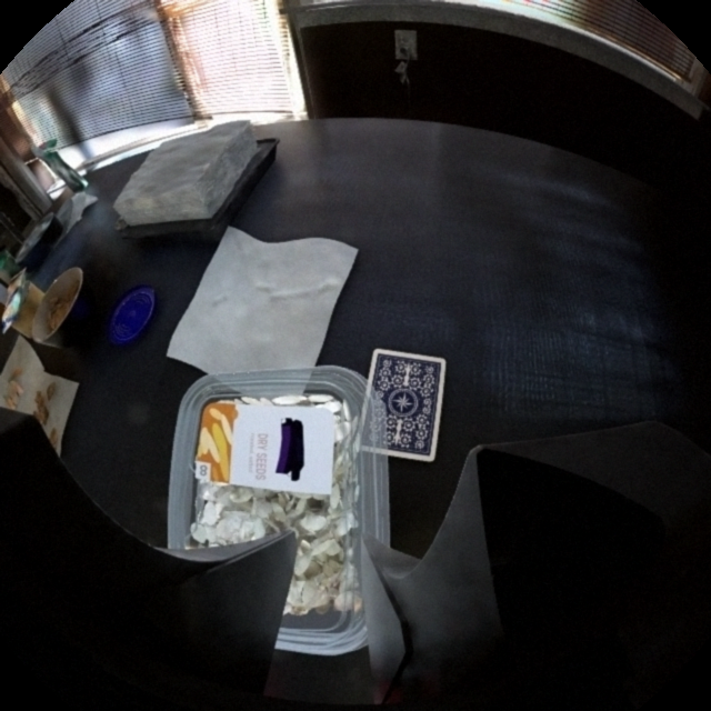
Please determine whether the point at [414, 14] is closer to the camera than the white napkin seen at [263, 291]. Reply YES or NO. NO
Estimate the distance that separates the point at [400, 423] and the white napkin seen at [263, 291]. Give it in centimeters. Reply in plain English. The 3D distance between the point at [400, 423] and the white napkin seen at [263, 291] comes to 19.0 cm.
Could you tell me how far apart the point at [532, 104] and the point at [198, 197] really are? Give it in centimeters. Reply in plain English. In the real scene, the point at [532, 104] and the point at [198, 197] are separated by 110.1 cm, point to point.
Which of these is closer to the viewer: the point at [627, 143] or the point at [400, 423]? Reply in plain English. Out of the point at [627, 143] and the point at [400, 423], closest to the camera is the point at [400, 423].
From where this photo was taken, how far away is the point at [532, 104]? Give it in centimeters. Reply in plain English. Seen from the camera, the point at [532, 104] lies at a depth of 69.5 cm.
